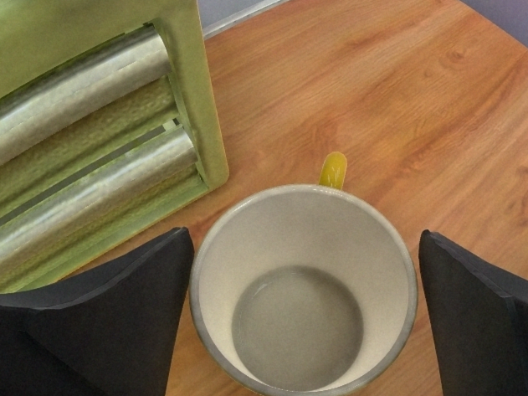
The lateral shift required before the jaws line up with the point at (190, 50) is 2 inches to the left.
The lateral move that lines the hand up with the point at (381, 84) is 2 inches to the right.
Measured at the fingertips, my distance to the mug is 4 inches.
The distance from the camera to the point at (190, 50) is 6 inches.
